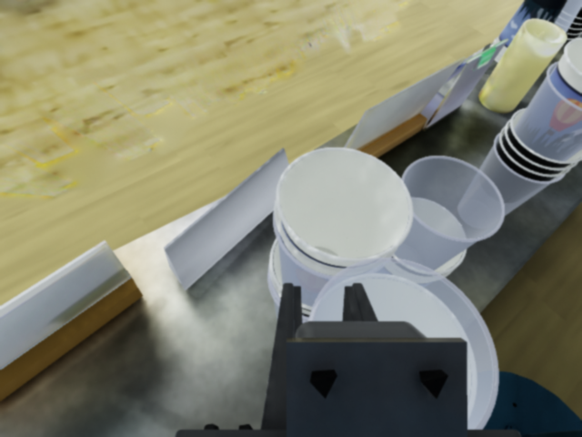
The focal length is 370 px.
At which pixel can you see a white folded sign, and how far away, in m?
(235, 208), 0.483 m

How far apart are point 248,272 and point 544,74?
0.781m

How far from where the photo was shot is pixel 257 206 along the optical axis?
0.518 meters

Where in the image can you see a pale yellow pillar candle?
(512, 74)

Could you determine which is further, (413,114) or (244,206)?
(413,114)

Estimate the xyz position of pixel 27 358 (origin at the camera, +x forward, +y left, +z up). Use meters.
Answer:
(0.392, 0.278, -0.147)

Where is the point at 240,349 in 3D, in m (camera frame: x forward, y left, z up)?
(0.442, 0.060, -0.155)

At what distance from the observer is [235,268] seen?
0.497m

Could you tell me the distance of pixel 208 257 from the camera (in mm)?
482

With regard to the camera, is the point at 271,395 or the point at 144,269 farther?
the point at 144,269

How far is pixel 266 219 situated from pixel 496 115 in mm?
508

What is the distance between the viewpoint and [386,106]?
0.495 m

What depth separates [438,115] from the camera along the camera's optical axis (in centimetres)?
65.6

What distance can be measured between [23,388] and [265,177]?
0.363 meters

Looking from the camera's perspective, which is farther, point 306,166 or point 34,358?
point 34,358

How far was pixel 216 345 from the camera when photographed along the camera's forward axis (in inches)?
17.39

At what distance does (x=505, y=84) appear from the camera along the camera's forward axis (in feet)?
2.211

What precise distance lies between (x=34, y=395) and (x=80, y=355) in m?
0.055

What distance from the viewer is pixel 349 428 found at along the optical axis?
0.182ft
